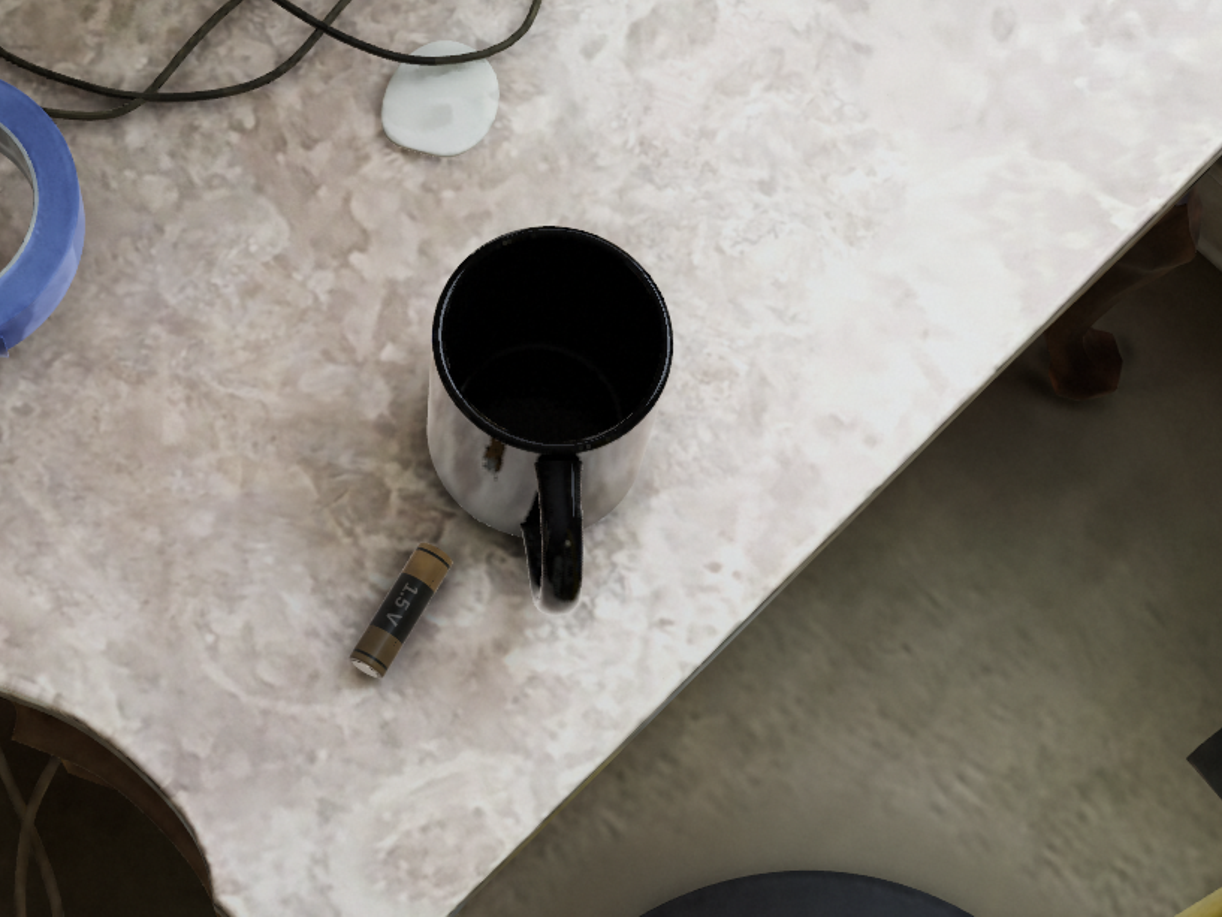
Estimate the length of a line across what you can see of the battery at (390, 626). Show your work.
Real size ≈ 5.1 cm
Edge pixels: (363, 671), (438, 549)
Size in the image = √((438 - 363)² + (671 - 549)²) = 143 px
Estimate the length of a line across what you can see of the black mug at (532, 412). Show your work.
Real size ≈ 7.9 cm
Edge pixels: (429, 380), (645, 447)
Size in the image = √((645 - 429)² + (447 - 380)²) = 226 px
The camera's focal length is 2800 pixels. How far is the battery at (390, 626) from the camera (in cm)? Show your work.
Depth = focal length × real size / size in the image = 2800 × 5.1 / 143 = 99.9 cm
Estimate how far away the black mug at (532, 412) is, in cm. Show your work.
Depth = focal length × real size / size in the image = 2800 × 7.9 / 226 = 97.9 cm
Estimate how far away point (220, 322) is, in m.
1.031
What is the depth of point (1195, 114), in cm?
110.0
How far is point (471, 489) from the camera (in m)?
0.985
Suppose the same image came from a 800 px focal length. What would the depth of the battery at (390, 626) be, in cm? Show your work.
Depth = focal length × real size / size in the image = 800 × 5.1 / 143 = 28.5 cm
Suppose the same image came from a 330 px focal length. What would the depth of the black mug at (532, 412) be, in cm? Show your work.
Depth = focal length × real size / size in the image = 330 × 7.9 / 226 = 11.5 cm
